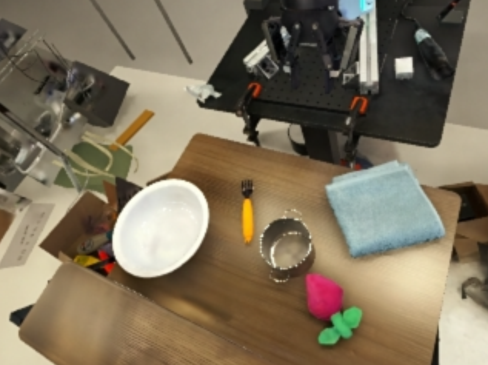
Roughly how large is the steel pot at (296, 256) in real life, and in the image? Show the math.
True size ≈ 11.1 cm
Edges: (274, 220), (301, 275)
Size in pixels = √((301 − 274)² + (275 − 220)²) = 61 px
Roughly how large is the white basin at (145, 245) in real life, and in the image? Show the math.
True size ≈ 21.0 cm
Edges: (121, 267), (199, 189)
Size in pixels = √((199 − 121)² + (267 − 189)²) = 110 px
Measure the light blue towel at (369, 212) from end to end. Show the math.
True size ≈ 17.0 cm
Edges: (338, 221), (426, 196)
Size in pixels = √((426 − 338)² + (221 − 196)²) = 91 px
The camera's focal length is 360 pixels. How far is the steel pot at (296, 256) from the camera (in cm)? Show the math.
Depth = focal length × true size / size in pixels = 360 × 11.1 / 61 = 65.5 cm
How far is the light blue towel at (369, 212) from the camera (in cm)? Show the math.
Depth = focal length × true size / size in pixels = 360 × 17.0 / 91 = 67.3 cm
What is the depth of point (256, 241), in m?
0.74
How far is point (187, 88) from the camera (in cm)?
98.8
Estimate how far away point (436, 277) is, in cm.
61.8
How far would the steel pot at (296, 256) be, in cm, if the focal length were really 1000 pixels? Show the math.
Depth = focal length × true size / size in pixels = 1000 × 11.1 / 61 = 182.0 cm
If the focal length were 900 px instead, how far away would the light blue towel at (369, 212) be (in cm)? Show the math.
Depth = focal length × true size / size in pixels = 900 × 17.0 / 91 = 168.1 cm
